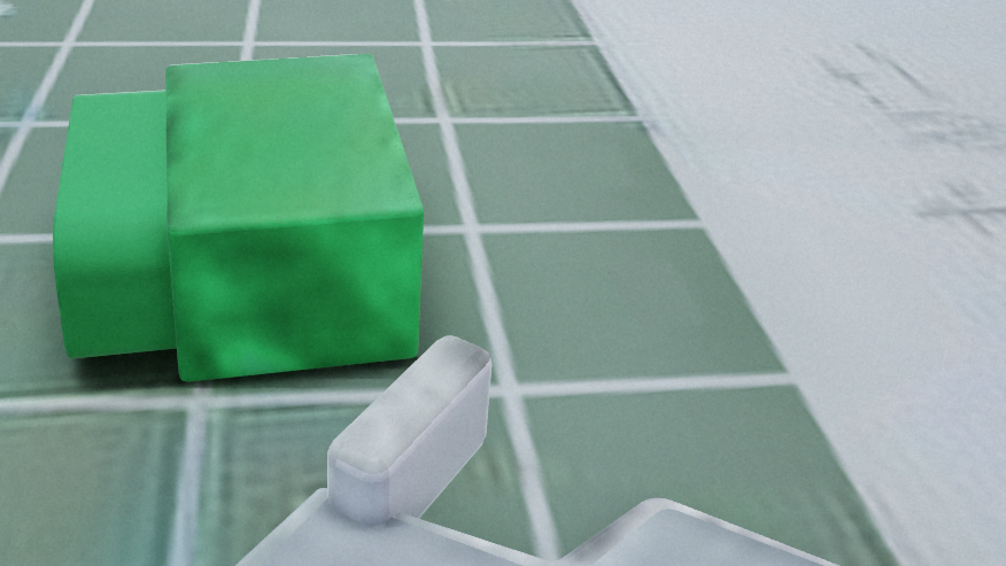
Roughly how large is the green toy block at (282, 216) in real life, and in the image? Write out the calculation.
Actual span ≈ 5.7 cm
Edges: (52, 230), (423, 208)
Span in pixels = √((423 − 52)² + (230 − 208)²) = 372 px
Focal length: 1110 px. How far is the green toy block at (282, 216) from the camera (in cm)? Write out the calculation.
Depth = focal length × actual span / span in pixels = 1110 × 5.7 / 372 = 17.0 cm
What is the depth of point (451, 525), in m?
0.155
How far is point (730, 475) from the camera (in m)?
0.165
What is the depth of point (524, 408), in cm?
17.6
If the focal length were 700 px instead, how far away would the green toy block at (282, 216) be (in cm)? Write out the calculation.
Depth = focal length × actual span / span in pixels = 700 × 5.7 / 372 = 10.7 cm
